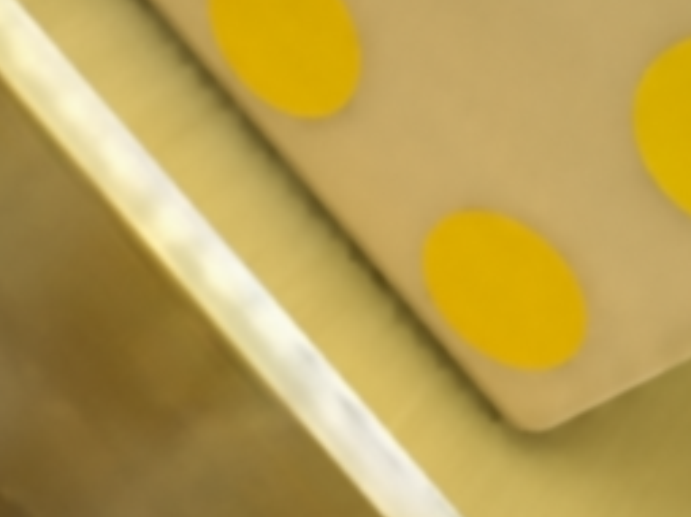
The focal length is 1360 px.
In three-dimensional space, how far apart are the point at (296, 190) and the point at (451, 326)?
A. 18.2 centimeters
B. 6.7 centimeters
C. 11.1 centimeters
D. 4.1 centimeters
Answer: D
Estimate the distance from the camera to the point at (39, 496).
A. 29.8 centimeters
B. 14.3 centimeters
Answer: A
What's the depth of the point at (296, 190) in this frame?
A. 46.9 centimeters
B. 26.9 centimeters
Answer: B
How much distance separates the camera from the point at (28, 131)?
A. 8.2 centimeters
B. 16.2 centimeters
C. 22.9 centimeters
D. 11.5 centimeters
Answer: C
